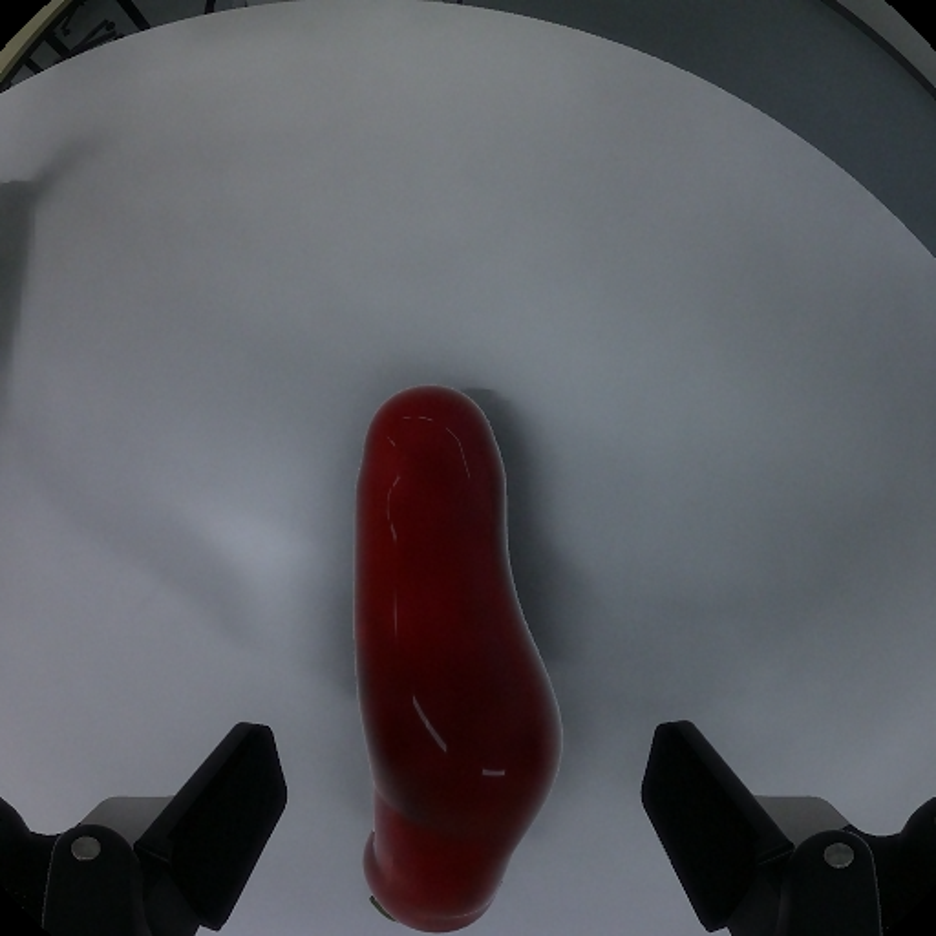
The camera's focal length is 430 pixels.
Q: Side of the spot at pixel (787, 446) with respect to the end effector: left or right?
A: Right
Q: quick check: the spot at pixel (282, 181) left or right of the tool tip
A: Left
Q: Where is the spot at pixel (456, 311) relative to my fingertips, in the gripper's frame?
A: 2 mm left / 93 mm up / 25 mm forward
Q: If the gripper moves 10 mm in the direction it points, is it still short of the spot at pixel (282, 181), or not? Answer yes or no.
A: Yes
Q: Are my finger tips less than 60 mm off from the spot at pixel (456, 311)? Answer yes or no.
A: No
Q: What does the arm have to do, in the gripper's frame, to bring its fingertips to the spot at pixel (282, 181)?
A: 52 mm left / 138 mm up / 26 mm forward
